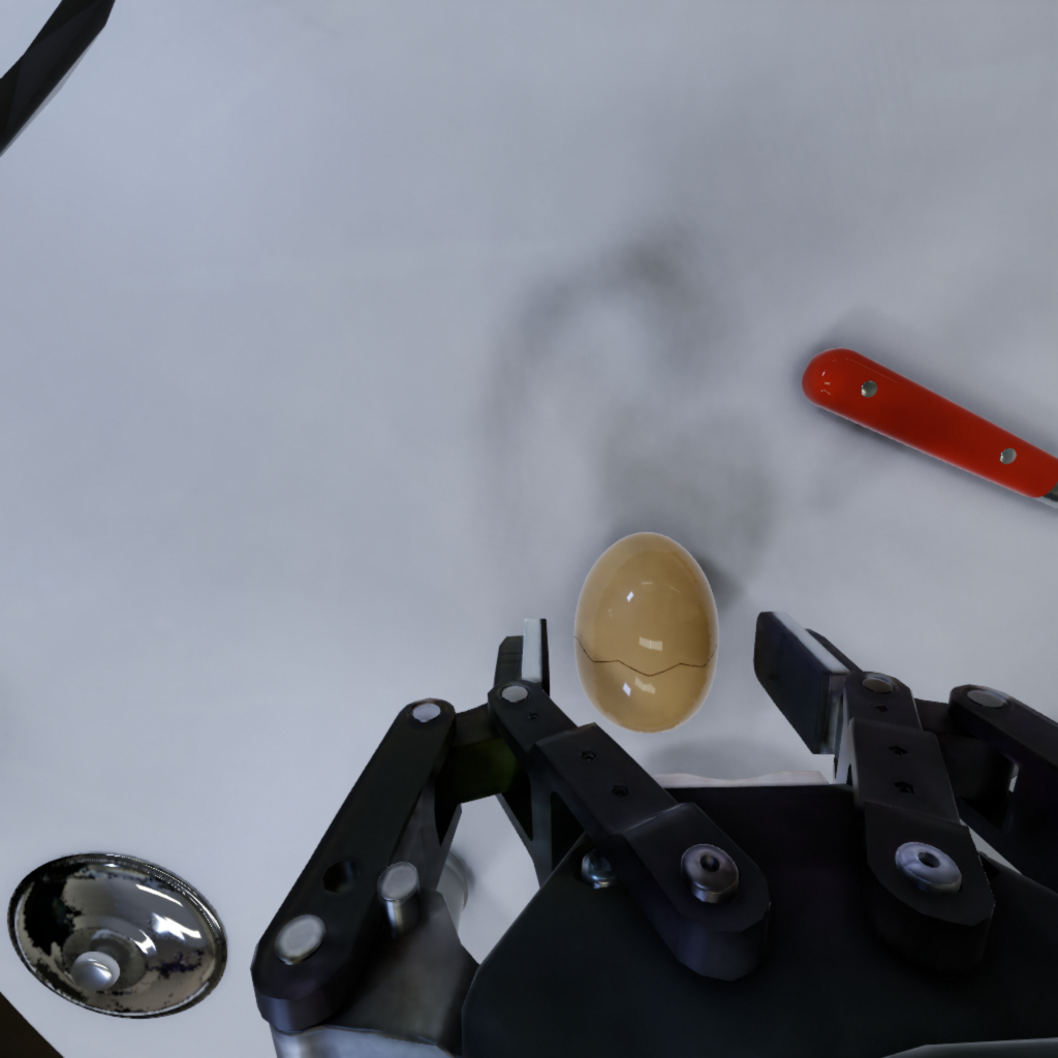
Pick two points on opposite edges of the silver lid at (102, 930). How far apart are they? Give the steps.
Actual size ≈ 9.4 cm
Endpoints: (10, 900), (224, 971)
Size in pixels = √((224 - 10)² + (971 - 900)²) = 225 px
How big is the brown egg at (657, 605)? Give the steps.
Actual size ≈ 4.0 cm
Endpoints: (582, 586), (717, 621)
Size in pixels = √((717 - 582)² + (621 - 586)²) = 139 px
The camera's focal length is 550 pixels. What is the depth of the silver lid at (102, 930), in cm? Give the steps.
Distance = focal length × actual size / size in pixels = 550 × 9.4 / 225 = 23.0 cm
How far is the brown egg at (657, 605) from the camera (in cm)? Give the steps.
Distance = focal length × actual size / size in pixels = 550 × 4.0 / 139 = 15.8 cm
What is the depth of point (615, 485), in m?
0.185
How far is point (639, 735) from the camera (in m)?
0.211
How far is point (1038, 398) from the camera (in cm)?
17.6
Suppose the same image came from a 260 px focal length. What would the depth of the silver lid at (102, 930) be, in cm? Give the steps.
Distance = focal length × actual size / size in pixels = 260 × 9.4 / 225 = 10.9 cm
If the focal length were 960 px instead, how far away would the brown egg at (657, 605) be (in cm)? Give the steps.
Distance = focal length × actual size / size in pixels = 960 × 4.0 / 139 = 27.6 cm
